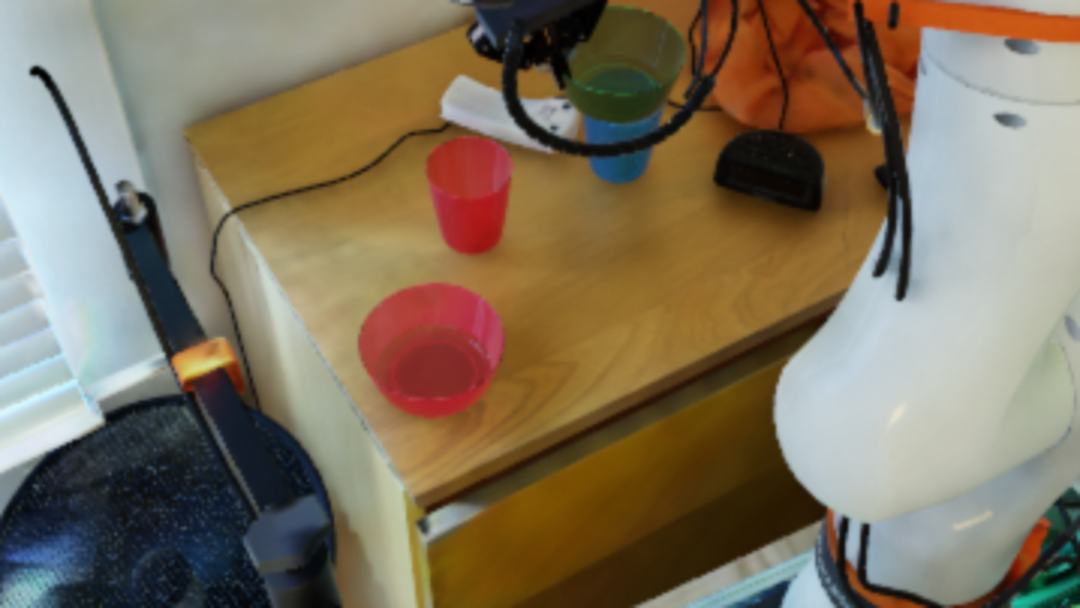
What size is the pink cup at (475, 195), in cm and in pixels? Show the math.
Actual size ≈ 10.1 cm
Edges: (461, 138), (489, 249)
Apparent size = √((489 − 461)² + (249 − 138)²) = 114 px
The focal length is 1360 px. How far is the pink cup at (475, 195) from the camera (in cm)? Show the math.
Depth = focal length × actual size / apparent size = 1360 × 10.1 / 114 = 120.5 cm
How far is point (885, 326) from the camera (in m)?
0.65
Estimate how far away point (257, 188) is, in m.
1.27
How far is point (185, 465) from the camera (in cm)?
144.5
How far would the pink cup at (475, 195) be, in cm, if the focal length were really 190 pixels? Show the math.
Depth = focal length × actual size / apparent size = 190 × 10.1 / 114 = 16.8 cm
